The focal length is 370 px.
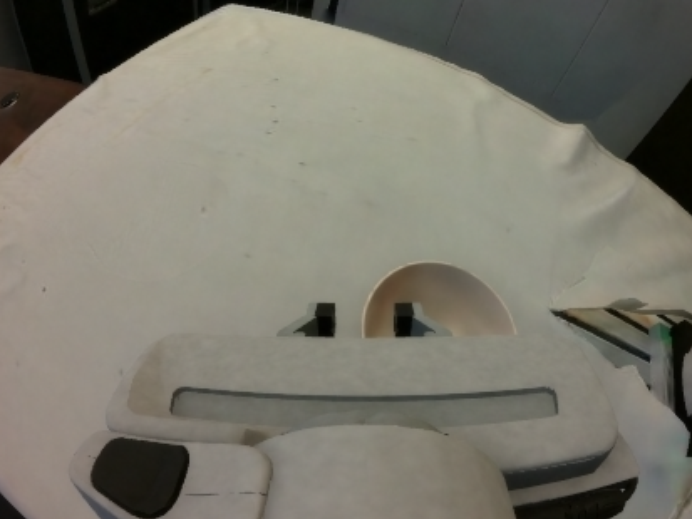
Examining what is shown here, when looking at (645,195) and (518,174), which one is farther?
(645,195)

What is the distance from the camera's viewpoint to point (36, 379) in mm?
218

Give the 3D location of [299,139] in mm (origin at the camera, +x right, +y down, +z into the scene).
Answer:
(-54, -137, 404)

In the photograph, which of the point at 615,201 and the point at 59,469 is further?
the point at 615,201

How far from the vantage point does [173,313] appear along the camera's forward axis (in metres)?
0.273

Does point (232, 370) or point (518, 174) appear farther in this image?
point (518, 174)

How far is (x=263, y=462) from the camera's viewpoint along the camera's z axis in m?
0.072

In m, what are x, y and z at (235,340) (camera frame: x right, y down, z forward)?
(-0.049, 0.035, 0.153)

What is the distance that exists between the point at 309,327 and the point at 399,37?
4.057ft

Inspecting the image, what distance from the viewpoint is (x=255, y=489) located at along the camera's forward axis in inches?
2.55

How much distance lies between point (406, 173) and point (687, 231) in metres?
0.601

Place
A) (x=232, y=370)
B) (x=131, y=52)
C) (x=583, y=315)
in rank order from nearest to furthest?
(x=232, y=370) → (x=583, y=315) → (x=131, y=52)

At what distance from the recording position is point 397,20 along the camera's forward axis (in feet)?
3.466

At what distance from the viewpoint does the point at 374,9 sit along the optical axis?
1050 millimetres

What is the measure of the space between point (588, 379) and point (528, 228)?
12.17 inches

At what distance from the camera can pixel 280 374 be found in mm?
134

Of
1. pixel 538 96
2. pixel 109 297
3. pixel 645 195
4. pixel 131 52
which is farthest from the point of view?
pixel 131 52

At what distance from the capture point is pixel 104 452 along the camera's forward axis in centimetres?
7.7

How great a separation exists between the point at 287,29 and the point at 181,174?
400 millimetres

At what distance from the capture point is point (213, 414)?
0.381 feet

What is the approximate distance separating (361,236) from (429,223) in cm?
7.7

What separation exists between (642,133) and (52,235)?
5.045 feet

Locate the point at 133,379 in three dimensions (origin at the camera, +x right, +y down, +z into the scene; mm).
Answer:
(-83, 45, 120)
